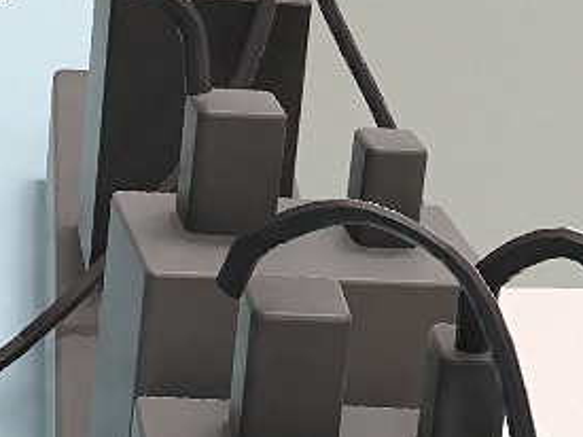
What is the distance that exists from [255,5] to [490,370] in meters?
0.229

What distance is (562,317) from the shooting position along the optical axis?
1.446m

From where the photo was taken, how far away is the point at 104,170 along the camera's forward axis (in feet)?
1.921

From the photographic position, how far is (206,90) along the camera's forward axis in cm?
43.5

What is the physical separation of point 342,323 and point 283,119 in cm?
8.4

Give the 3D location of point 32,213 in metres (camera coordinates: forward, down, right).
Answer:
(0.724, -0.001, -0.064)

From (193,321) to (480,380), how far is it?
0.077 m

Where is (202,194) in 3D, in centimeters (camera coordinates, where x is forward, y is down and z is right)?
(43.8, -0.4, -1.3)

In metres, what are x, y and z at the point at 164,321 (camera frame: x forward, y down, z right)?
(0.424, 0.015, -0.018)

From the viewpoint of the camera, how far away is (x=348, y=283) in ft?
1.404

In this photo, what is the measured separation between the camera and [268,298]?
36.1 cm

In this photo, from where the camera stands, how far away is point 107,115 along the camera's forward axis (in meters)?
0.582

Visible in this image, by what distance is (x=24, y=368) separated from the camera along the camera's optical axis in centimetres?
63.2

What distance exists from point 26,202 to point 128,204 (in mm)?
284

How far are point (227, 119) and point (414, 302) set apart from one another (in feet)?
0.128

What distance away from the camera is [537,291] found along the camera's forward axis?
4.852 feet

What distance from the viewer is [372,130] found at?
44.6 cm
